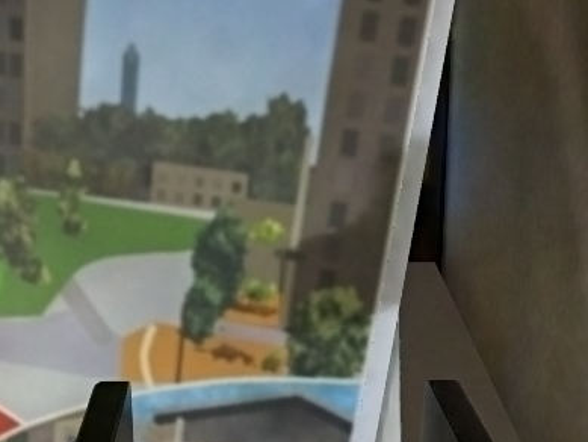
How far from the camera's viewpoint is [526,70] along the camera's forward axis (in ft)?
1.547

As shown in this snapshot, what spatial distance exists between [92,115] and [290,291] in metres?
0.062

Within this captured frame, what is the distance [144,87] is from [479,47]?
480 mm

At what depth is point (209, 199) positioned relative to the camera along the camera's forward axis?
18.4 cm

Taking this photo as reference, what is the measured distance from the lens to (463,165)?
0.682m

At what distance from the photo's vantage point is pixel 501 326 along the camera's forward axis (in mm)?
528

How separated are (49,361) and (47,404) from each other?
0.013 metres

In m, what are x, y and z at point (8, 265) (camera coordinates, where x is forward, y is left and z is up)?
(0.190, 0.071, -0.011)

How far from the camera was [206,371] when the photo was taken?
7.66 inches

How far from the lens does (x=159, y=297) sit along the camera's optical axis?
191mm

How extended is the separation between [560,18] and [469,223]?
0.863ft

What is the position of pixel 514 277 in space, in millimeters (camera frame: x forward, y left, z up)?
(492, -136, -36)

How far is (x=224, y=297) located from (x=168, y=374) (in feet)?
0.085

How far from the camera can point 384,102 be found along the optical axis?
0.177m

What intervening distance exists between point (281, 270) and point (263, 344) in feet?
0.065

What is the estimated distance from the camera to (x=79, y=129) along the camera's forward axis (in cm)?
18.1

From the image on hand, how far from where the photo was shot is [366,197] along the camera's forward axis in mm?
182

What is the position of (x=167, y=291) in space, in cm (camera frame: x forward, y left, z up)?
(19.0, 3.1, -1.7)
